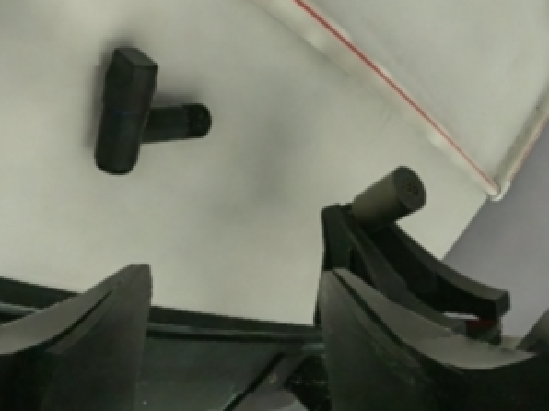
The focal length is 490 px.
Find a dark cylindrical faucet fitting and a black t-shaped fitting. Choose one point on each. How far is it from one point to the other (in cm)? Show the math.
Dark cylindrical faucet fitting: pixel (406, 183), depth ≈ 27.6 cm
Black t-shaped fitting: pixel (175, 122), depth ≈ 25.8 cm
Difference in the image plane ≈ 13.7 cm
Depth difference = 27.6 - 25.8 = 1.8 cm
Total distance = √(difference in the image plane² + depth difference²) = √(13.7² + 1.8²) = 13.8 cm
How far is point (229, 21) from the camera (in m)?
0.268
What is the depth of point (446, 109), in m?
0.497
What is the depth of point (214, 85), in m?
0.288
